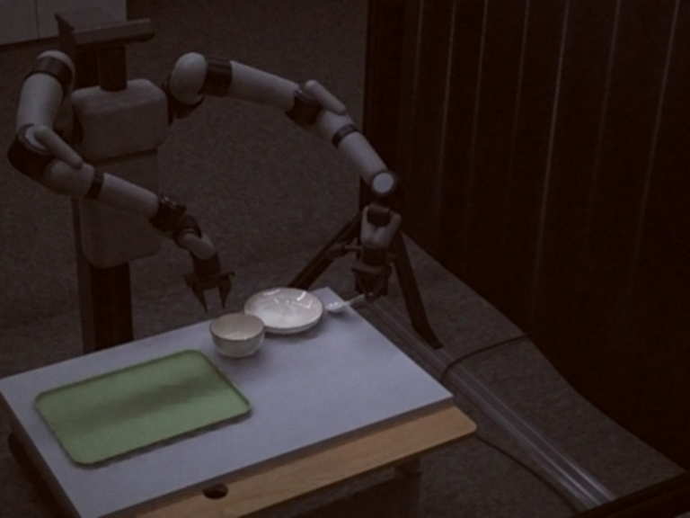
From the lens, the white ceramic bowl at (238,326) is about 2.79 metres away.
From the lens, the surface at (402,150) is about 4.47 metres away.
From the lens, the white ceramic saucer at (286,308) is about 2.89 metres away.
